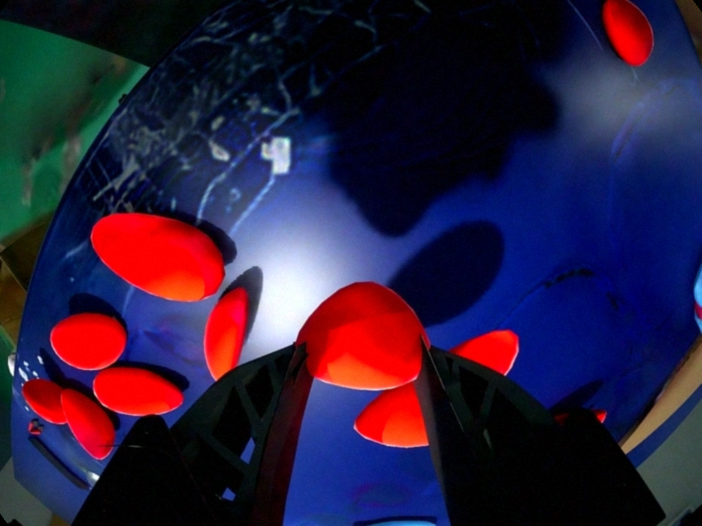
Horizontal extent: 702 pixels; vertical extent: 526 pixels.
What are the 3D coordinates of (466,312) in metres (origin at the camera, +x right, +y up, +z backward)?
(0.078, -0.033, -0.188)

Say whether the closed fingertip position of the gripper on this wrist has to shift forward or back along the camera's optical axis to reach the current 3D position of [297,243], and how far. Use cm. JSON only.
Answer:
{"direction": "forward", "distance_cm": 6.0}

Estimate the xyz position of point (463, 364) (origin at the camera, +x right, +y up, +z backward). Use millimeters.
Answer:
(32, -29, -77)

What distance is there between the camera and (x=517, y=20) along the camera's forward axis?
0.124 meters

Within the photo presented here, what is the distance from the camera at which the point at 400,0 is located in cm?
12.2

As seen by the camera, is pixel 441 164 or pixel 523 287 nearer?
pixel 441 164

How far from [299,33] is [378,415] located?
0.648 ft

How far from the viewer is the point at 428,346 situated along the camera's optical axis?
8.8 centimetres

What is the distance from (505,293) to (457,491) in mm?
162

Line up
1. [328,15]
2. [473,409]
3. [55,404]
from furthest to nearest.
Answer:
[55,404], [328,15], [473,409]

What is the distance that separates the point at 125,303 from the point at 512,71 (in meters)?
0.308

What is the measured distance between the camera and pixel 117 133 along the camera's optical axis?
0.138 m

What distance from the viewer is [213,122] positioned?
14.3 centimetres

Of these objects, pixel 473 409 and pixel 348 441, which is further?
pixel 348 441

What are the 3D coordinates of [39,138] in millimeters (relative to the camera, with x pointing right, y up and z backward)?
(-1402, 560, -716)

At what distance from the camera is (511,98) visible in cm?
14.3

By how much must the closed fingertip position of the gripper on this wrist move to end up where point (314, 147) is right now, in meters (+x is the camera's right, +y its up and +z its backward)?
(-0.024, 0.087, -0.043)

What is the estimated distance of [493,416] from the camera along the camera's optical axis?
63 mm

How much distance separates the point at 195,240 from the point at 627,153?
31.6 cm

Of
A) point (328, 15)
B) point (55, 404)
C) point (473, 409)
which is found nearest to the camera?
point (473, 409)

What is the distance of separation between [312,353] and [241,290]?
0.302 ft

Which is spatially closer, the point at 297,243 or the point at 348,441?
the point at 297,243

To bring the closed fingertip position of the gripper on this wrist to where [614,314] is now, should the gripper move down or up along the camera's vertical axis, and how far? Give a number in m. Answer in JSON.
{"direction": "down", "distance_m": 0.023}

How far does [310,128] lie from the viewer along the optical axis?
14.7 cm

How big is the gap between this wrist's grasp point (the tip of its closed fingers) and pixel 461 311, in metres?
0.106

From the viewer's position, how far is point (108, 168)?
5.70 inches

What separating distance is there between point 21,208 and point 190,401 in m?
1.674
